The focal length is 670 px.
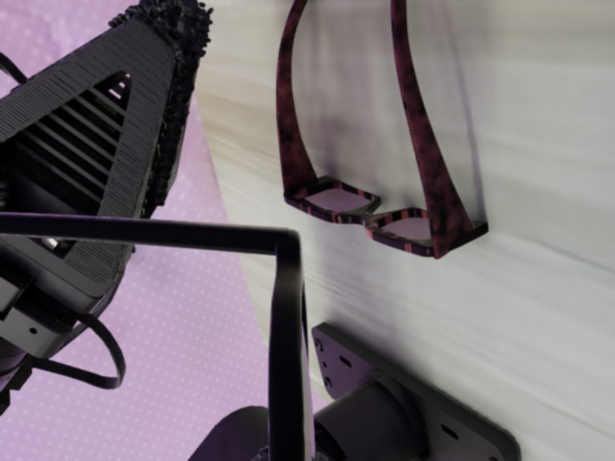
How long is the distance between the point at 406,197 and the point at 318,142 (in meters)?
0.085

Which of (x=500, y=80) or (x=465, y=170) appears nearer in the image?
(x=500, y=80)

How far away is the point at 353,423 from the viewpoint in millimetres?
428

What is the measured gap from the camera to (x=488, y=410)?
39.4 centimetres

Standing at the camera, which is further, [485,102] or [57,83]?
[485,102]

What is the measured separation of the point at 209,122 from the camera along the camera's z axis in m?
0.580

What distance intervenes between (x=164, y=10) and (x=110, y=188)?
6.6 cm

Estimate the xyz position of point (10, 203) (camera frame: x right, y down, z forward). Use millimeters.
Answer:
(-90, -8, 204)

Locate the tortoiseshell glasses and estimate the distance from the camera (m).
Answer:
[332, 197], 0.427 m

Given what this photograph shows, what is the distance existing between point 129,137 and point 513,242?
0.197 meters

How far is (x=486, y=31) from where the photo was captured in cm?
28.4

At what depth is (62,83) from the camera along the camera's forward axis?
0.626ft

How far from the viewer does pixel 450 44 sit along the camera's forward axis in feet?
0.998

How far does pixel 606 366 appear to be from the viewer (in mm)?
301

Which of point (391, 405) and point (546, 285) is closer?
point (546, 285)

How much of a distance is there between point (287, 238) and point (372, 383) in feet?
1.229

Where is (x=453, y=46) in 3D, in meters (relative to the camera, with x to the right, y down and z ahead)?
(0.066, -0.083, 0.303)

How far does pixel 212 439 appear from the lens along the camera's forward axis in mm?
414
